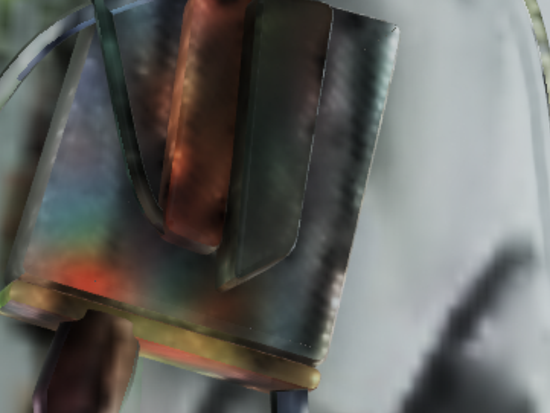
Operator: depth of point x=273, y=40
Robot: 73.2 centimetres.
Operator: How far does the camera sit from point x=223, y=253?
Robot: 73.1 centimetres.
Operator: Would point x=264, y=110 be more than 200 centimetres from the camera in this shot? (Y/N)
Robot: N.
